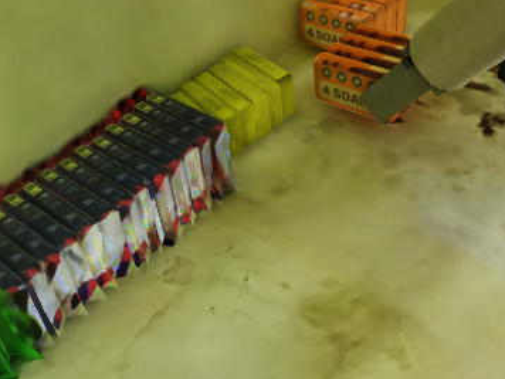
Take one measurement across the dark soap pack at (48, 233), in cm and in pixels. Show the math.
True size ≈ 9.9 cm
Edge pixels: (14, 193), (105, 299)
Size in pixels = sqrt((105 - 14)^2 + (299 - 193)^2) = 140 px
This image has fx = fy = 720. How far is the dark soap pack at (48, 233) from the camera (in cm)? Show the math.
Depth = focal length * true size / size in pixels = 720 * 9.9 / 140 = 50.9 cm
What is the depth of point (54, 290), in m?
0.476
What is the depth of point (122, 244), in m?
0.497
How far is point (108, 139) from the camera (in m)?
0.534
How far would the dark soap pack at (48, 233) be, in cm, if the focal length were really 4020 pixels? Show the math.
Depth = focal length * true size / size in pixels = 4020 * 9.9 / 140 = 284.3 cm
